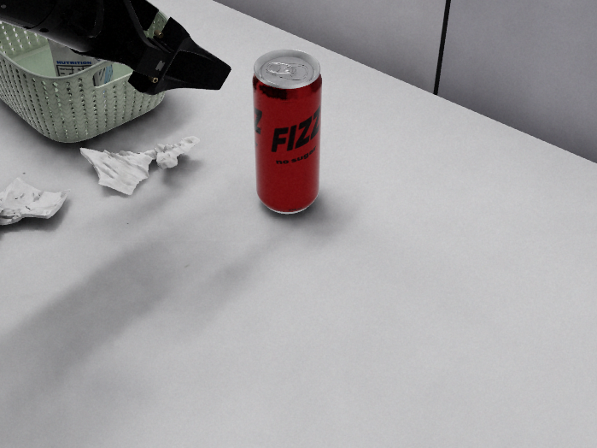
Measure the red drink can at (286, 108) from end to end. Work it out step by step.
Real size ≈ 14.8 cm
Edge pixels: (286, 48), (286, 213)
Apparent size = 213 - 48 = 165 px
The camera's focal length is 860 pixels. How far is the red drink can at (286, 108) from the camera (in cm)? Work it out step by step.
Distance from the camera = focal length * real size / apparent size = 860 * 14.8 / 165 = 77.1 cm
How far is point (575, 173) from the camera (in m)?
0.86
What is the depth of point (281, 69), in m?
0.71
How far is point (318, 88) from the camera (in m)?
0.71
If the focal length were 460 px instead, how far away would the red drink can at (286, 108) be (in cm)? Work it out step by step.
Distance from the camera = focal length * real size / apparent size = 460 * 14.8 / 165 = 41.3 cm
